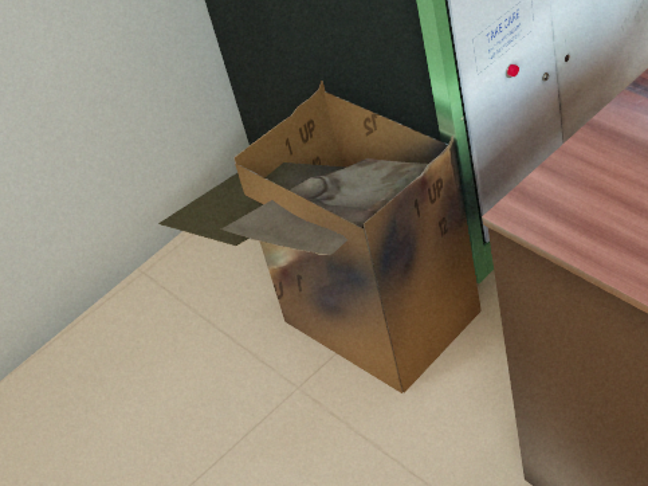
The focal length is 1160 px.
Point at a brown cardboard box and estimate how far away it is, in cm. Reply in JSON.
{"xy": [345, 281], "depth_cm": 245.6}
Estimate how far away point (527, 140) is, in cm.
262.0
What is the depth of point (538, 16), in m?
2.486
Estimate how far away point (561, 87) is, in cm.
265.3
